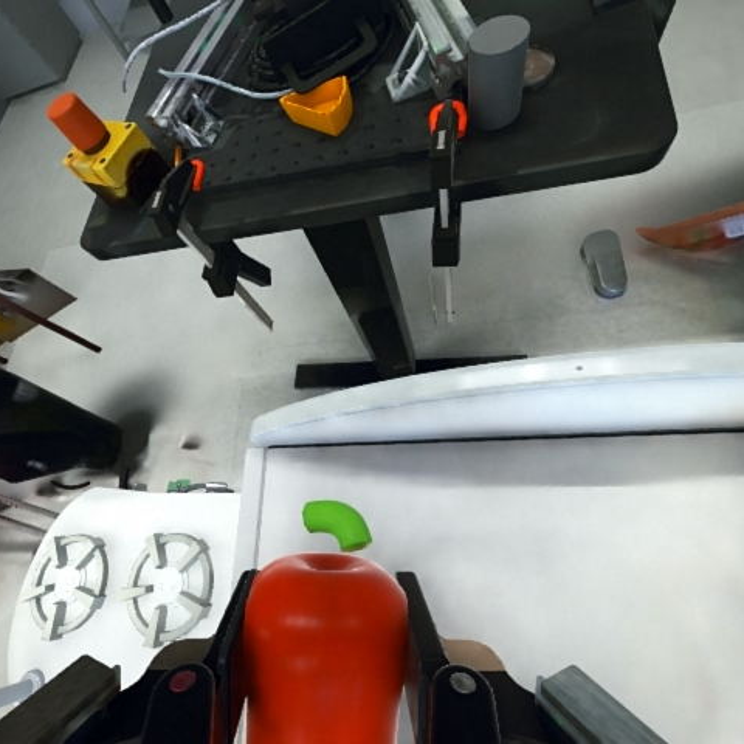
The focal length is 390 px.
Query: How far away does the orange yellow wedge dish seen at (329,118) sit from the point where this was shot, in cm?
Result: 37.1 cm
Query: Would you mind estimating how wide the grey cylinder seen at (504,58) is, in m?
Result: 0.043 m
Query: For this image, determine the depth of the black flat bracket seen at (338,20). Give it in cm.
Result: 37.9 cm
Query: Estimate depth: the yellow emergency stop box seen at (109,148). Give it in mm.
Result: 408 mm
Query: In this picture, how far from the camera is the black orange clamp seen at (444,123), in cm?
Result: 30.4 cm
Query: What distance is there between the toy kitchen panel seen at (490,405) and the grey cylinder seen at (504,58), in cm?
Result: 31.9 cm
